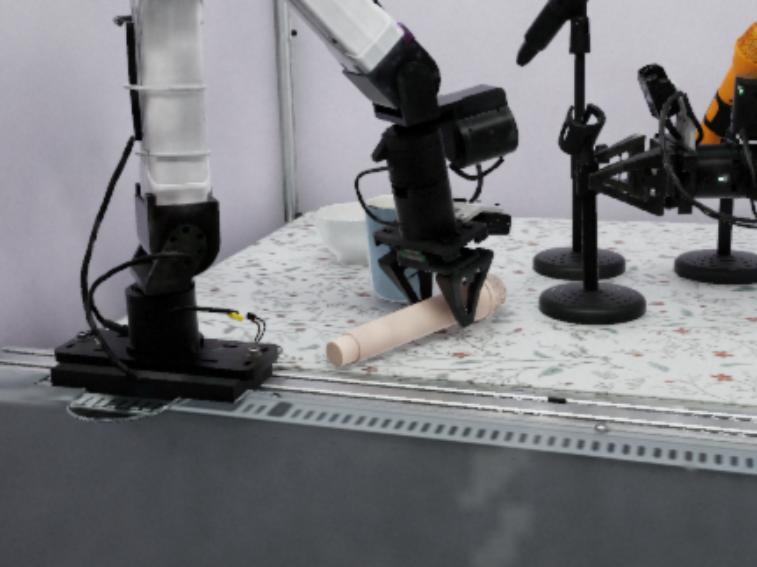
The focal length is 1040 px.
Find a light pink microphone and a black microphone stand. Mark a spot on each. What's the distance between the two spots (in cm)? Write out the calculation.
Light pink microphone: pixel (387, 329), depth ≈ 99.9 cm
Black microphone stand: pixel (566, 306), depth ≈ 108.9 cm
Gap in the image plane ≈ 19.0 cm
Depth gap = 108.9 − 99.9 = 9.0 cm
Straight-line distance = √(gap in the image plane² + depth gap²) = √(19.0² + 9.0²) = 21.0 cm
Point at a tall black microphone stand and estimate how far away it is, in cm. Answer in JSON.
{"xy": [582, 39], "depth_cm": 121.8}
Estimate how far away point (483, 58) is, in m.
1.592
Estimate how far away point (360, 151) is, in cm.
169.1
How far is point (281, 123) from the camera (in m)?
1.697
